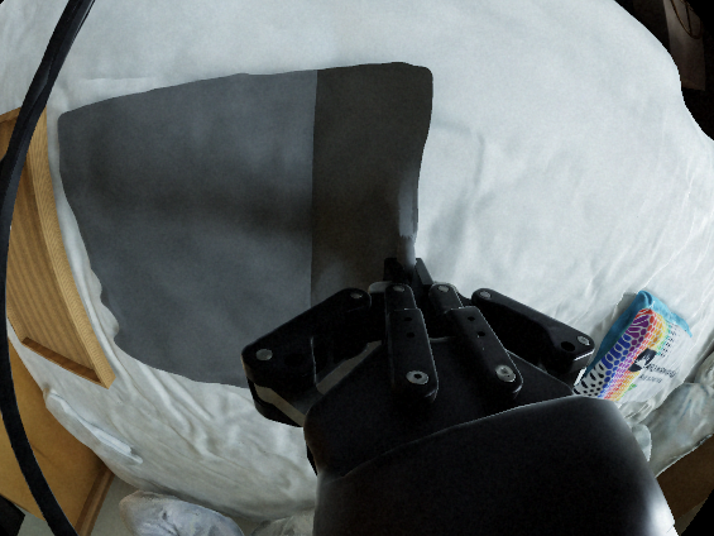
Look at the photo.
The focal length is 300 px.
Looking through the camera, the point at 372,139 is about 6.2 inches away.
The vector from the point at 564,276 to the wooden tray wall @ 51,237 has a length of 20.2 inches.
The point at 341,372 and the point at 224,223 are 6.4 inches apart.
